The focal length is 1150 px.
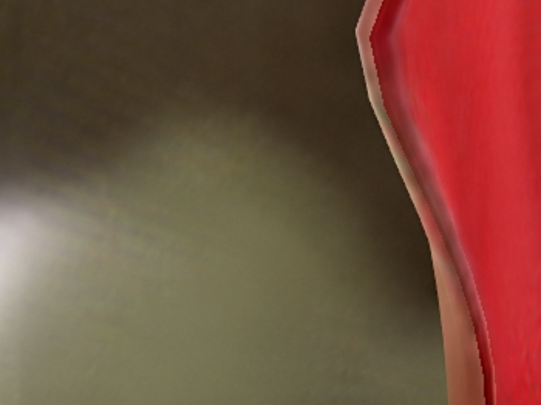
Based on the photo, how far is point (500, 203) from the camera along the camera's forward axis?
11.0cm

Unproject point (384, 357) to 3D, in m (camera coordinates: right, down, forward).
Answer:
(0.015, 0.020, 0.150)

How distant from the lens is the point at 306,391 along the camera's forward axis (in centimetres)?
14.6

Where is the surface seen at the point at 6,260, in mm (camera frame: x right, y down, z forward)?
(-26, 6, 120)

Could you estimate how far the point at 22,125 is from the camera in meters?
0.114

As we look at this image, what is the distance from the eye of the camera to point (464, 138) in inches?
3.83

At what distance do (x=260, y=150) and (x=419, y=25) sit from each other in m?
0.052

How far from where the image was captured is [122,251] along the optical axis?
125 mm

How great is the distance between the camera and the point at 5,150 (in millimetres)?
115

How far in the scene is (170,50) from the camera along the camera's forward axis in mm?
118

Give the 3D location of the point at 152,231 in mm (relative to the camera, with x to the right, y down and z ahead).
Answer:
(-13, 3, 126)

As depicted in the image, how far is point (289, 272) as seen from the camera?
0.137 metres

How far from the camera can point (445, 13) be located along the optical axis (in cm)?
8.9
